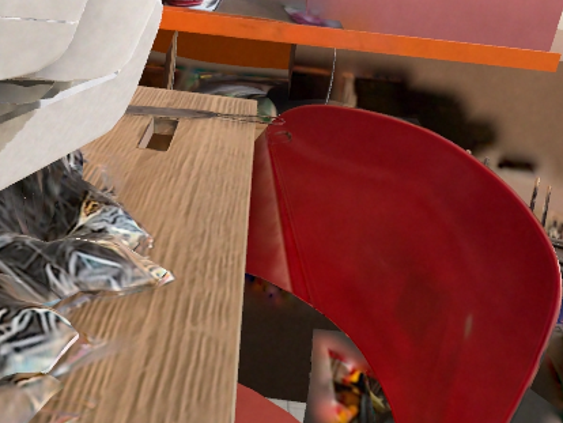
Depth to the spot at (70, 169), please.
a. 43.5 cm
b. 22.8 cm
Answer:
a
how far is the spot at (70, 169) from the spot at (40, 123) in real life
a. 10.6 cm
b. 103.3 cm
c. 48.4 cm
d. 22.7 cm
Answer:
d
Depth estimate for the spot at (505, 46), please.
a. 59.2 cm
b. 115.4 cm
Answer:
b
